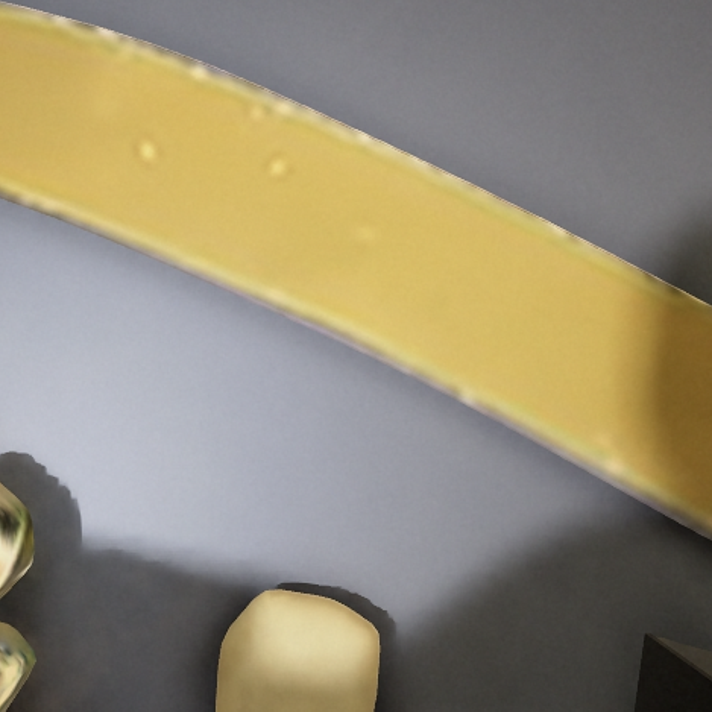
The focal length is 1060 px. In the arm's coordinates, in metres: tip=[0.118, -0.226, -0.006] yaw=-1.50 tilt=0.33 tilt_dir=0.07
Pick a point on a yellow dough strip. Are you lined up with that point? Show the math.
Yellow dough strip: pixel (14, 117)
Going straight down, the gripper lands at: (296, 679)
Gap right in the image ≈ -0.043 m
Gap up in the image ≈ 0.074 m
Image right, in the arm's axes = (cos(yaw), sin(yaw)) = (cos(-1.50), sin(-1.50)) = (0.071, -0.997)
Image up, in the arm's axes = (-sin(yaw), cos(yaw)) = (0.997, 0.071)
Move = gap right × image right + gap up × image up = -0.043 × (0.071, -0.997) + 0.074 × (0.997, 0.071) = (0.071, 0.048) m
Target = tip + move = (0.118, -0.226) + (0.071, 0.048) = (0.189, -0.178) m
Length of the move = √(0.071² + 0.048²) = 0.086 m
Lined up (within 0.02 m)? 0.086 ≥ 0.02, so no
